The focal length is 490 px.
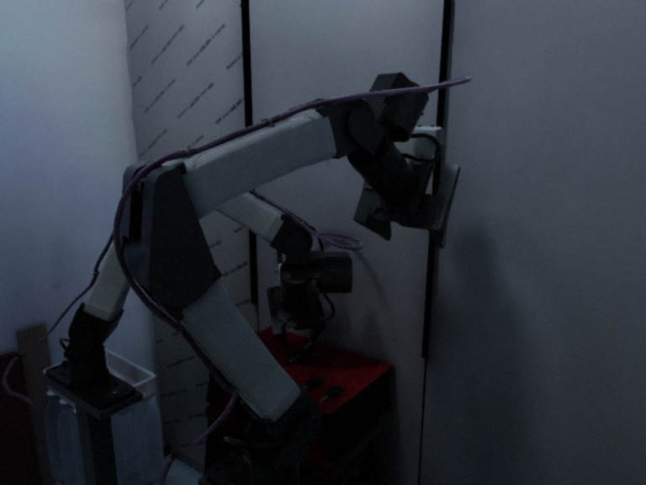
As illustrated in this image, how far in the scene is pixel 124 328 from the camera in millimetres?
1411

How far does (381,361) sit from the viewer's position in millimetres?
973

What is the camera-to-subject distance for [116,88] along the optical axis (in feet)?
4.191

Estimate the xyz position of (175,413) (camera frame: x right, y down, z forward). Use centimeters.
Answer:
(-44.5, 51.3, 148.7)

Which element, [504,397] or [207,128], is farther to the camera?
[207,128]

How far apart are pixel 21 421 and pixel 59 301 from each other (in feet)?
0.977

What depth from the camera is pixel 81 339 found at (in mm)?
841

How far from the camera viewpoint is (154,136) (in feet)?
4.219

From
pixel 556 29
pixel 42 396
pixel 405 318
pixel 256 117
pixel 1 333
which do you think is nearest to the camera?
pixel 556 29

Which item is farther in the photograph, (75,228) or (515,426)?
(75,228)

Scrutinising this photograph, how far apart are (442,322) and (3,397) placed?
3.388ft

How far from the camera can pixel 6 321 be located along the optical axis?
1155mm

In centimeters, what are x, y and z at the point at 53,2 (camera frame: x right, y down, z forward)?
(-61.8, -54.8, 113.0)

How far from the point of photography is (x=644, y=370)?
0.701 m

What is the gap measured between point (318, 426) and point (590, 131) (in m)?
0.541

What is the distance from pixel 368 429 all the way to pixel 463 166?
503 millimetres

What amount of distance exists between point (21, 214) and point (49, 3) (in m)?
0.484

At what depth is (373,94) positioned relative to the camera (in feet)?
1.742

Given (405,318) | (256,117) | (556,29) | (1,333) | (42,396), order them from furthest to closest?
(42,396) → (1,333) → (256,117) → (405,318) → (556,29)

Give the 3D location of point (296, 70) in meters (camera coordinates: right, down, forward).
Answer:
(-0.052, -0.338, 0.968)

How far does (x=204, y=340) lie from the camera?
504 mm

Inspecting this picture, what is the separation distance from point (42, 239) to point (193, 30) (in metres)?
0.614

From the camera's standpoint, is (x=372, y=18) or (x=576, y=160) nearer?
(x=576, y=160)
